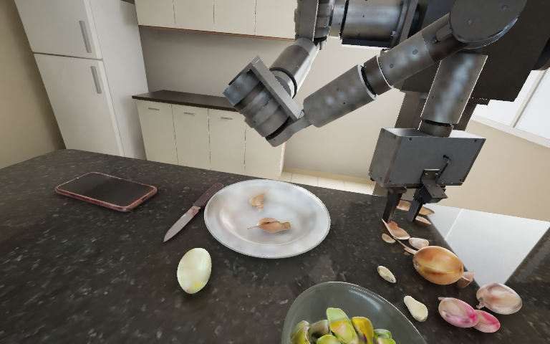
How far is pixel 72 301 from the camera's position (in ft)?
0.88

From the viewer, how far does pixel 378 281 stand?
1.090 feet

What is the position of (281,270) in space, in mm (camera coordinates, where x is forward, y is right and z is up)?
(334, 9, -145)

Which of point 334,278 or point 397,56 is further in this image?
point 334,278

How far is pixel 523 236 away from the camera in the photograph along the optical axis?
45.9 centimetres

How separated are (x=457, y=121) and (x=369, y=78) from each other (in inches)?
5.45

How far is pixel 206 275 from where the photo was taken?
0.29m

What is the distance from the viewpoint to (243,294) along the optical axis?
0.30 m

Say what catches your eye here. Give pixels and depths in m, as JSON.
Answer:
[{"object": "peeled white onion", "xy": [196, 273], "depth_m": 0.282}, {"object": "large pink garlic clove", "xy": [455, 307], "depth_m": 0.273}, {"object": "onion skin", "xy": [401, 233], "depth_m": 0.423}, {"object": "black phone", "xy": [126, 193], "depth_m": 0.452}, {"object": "long green pepper chunk", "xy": [340, 327], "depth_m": 0.237}, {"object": "unpeeled golden onion", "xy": [443, 261], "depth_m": 0.312}]

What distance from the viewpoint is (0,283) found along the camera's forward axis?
0.919 ft

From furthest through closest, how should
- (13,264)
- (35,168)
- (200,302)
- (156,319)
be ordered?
(35,168)
(13,264)
(200,302)
(156,319)

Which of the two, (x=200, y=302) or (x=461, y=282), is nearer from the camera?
(x=200, y=302)

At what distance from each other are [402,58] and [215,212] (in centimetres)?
35.8

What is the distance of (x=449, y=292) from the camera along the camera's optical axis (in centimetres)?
32.5

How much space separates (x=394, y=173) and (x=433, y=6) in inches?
17.55

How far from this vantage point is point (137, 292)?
286 millimetres

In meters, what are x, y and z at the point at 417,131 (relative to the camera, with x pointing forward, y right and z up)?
(0.349, 0.219, 0.062)

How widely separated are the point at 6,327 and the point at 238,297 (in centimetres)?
24.3
